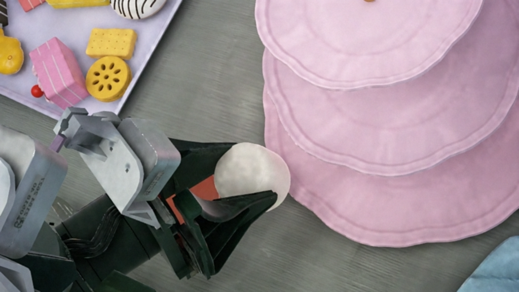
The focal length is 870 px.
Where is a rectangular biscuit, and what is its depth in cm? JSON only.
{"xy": [103, 43], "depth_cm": 88.3}
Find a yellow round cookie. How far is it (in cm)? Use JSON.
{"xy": [109, 72], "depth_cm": 86.7}
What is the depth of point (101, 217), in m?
0.605
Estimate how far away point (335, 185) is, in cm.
75.3
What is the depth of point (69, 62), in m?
0.869
